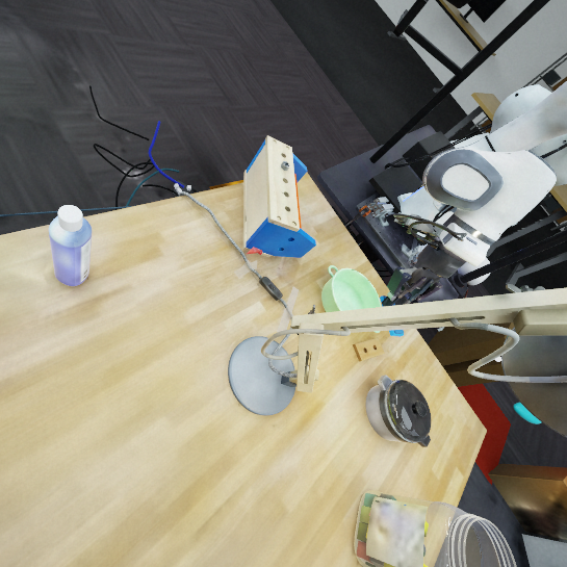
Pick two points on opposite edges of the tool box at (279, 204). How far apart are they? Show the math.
Real size ≈ 27.3 cm
Opposite edges: (279, 141), (279, 256)
Size in pixels = 256 − 141 = 115 px
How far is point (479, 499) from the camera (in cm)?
174.7
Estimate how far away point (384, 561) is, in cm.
46.3
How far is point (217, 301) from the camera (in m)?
0.598
